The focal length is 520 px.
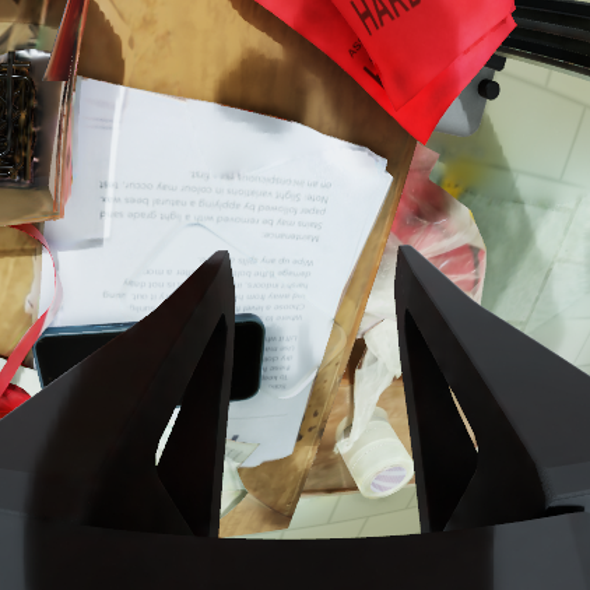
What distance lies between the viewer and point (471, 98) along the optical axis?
944 mm

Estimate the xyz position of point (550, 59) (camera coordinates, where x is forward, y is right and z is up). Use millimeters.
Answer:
(609, 356, 324)

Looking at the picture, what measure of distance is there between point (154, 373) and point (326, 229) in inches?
12.00

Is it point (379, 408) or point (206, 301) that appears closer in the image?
point (206, 301)

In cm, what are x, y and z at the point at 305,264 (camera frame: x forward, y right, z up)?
(37.3, 0.8, 2.2)

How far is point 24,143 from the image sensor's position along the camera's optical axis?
0.856 ft

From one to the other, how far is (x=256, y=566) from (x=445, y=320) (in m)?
0.049

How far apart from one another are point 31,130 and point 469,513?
0.287 meters

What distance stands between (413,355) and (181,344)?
51 mm

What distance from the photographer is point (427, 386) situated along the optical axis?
0.103 metres

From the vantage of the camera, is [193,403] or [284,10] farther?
[284,10]

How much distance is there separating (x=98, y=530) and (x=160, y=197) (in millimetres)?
291

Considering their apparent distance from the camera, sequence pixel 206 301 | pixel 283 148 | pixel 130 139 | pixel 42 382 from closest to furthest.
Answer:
pixel 206 301 < pixel 130 139 < pixel 283 148 < pixel 42 382

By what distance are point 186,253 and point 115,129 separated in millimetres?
96

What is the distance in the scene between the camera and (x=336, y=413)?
978mm

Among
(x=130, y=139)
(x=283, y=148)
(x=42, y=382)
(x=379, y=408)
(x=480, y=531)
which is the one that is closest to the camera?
(x=480, y=531)

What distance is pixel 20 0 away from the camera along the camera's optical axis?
8.93 inches

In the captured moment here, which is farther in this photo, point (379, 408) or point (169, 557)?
point (379, 408)

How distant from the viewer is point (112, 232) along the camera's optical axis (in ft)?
1.036

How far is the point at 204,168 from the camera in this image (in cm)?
31.3

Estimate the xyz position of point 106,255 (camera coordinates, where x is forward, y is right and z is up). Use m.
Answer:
(0.322, -0.122, 0.025)

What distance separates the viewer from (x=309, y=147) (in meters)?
0.326

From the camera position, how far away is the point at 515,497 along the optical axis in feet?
0.169
